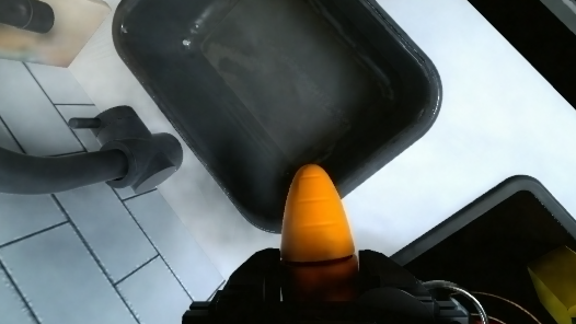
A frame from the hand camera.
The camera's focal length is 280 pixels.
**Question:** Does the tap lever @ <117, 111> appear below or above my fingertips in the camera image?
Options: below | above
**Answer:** above

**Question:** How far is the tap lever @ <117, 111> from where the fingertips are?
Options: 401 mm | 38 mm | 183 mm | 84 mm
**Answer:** 183 mm

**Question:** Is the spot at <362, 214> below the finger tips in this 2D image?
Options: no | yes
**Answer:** no

